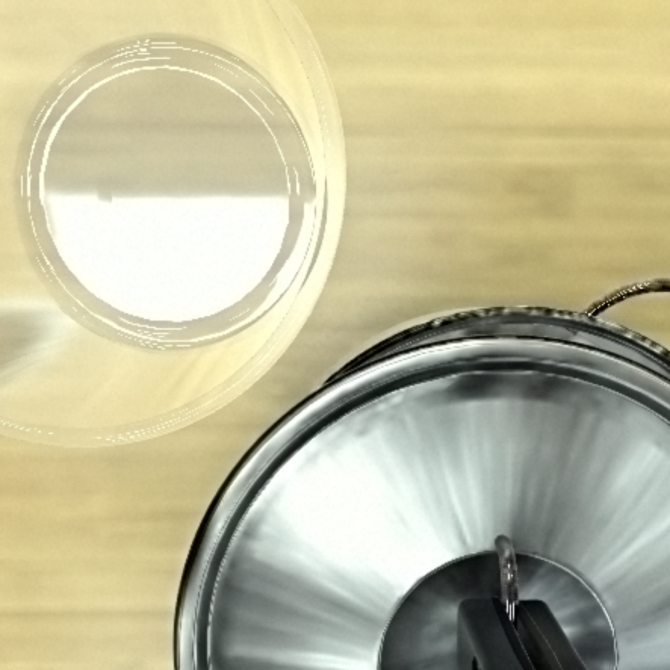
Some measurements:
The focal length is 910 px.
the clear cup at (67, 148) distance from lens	235 millimeters.
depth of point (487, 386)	165 millimeters.
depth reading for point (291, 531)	166 millimeters.
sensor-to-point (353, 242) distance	246 millimeters.
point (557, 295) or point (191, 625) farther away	Point (557, 295).
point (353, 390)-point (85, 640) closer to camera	Point (353, 390).
